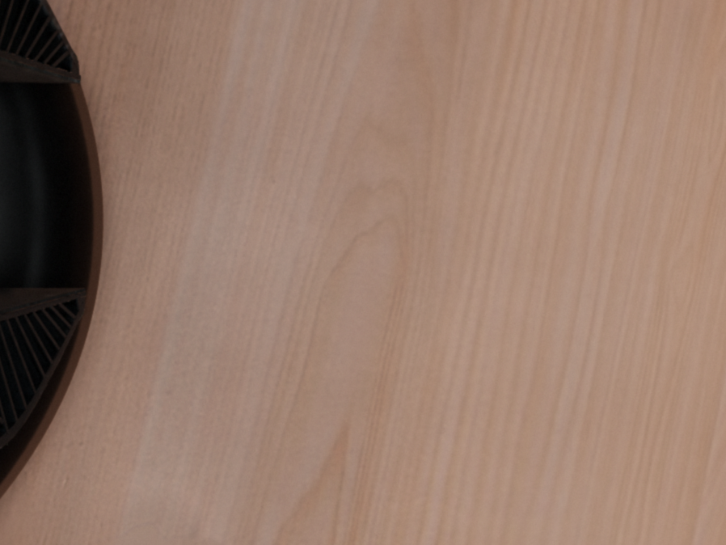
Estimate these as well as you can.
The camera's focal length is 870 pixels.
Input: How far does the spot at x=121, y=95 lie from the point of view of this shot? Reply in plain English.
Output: That's 230 mm.
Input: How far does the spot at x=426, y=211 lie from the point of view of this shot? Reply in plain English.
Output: That's 295 mm.
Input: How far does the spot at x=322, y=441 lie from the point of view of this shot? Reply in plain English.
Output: That's 277 mm.
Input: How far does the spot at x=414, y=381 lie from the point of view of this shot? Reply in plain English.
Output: That's 298 mm.
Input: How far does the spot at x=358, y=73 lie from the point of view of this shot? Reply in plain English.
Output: That's 274 mm.
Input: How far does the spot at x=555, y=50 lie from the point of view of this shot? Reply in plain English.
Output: That's 327 mm.
